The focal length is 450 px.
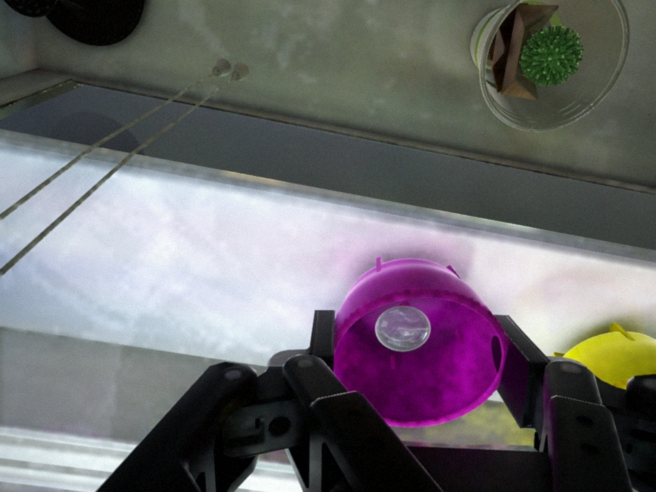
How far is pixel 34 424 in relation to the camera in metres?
0.162

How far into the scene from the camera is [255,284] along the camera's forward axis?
184 mm

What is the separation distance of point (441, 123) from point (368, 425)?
394 mm

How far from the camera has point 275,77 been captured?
41.7 centimetres

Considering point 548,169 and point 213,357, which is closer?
point 213,357

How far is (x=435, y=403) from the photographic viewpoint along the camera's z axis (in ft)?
0.547

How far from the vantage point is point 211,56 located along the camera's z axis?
0.408 m

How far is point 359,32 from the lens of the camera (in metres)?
0.397

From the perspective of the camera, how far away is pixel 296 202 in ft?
0.545

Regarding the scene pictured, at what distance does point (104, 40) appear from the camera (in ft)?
1.304

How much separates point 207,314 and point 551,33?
11.41 inches

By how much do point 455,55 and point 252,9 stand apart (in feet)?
0.603

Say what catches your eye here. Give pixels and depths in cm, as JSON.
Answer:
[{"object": "green spiky ball", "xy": [555, 65], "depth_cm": 30.6}, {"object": "clear glass gem", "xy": [405, 332], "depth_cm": 17.2}]

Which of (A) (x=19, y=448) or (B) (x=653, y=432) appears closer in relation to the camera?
(B) (x=653, y=432)

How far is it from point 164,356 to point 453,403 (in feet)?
0.408

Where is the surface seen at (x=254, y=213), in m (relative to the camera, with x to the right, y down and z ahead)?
(-0.028, -0.012, 0.168)

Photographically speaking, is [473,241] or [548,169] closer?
[473,241]

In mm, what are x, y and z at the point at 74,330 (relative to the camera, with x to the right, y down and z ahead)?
(-112, 37, 199)
